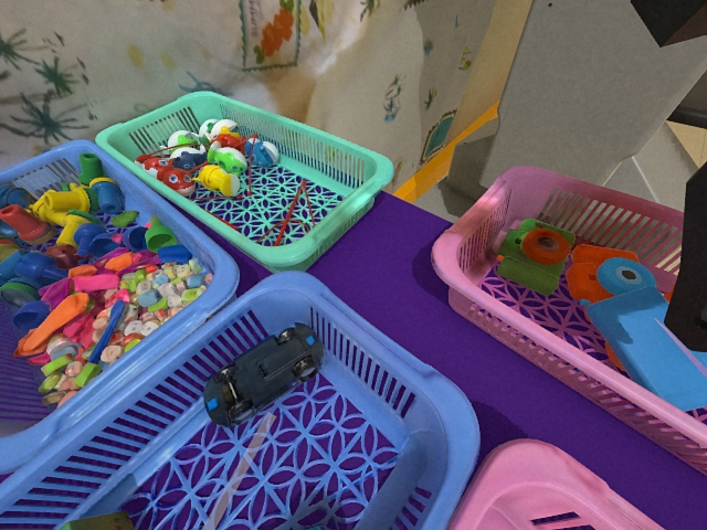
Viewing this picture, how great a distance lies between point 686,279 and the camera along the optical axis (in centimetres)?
11.0

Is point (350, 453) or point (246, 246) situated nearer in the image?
point (350, 453)

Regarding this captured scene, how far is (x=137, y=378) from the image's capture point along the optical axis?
5.21 inches

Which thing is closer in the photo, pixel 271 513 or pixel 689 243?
pixel 689 243

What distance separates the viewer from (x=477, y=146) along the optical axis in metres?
0.667

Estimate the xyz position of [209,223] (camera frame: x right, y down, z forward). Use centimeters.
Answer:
(-9.8, -2.8, 19.3)

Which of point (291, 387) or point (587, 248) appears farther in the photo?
point (587, 248)

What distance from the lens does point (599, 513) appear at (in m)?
0.093

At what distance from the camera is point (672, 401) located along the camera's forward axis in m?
0.136

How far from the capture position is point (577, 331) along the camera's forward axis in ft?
0.576

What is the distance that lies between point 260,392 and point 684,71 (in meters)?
0.472

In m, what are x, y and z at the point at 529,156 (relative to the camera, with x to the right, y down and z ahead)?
(0.266, -0.164, 0.428)

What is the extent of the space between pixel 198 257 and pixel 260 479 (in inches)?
5.95

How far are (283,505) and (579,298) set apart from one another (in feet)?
0.686

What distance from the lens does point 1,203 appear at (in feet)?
0.774

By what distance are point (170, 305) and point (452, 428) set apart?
0.188 m

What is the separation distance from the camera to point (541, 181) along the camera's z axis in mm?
209
